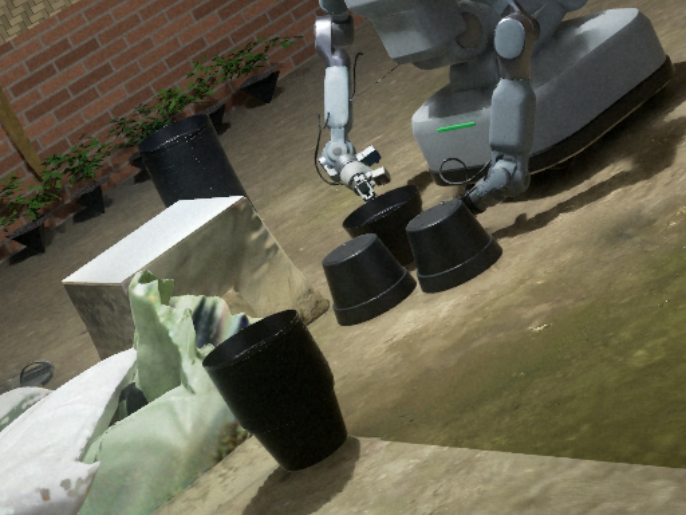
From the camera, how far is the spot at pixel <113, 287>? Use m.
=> 4.18m
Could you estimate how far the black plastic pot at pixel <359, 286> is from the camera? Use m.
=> 4.13m
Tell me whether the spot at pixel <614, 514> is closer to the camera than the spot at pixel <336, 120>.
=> yep
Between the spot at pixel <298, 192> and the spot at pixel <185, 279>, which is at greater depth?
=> the spot at pixel <298, 192>
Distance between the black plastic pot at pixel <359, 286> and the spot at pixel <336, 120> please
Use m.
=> 0.76m
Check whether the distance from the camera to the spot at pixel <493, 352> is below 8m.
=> yep
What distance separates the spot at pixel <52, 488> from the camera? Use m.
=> 3.57m
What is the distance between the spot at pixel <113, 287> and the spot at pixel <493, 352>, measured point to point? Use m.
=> 1.10m
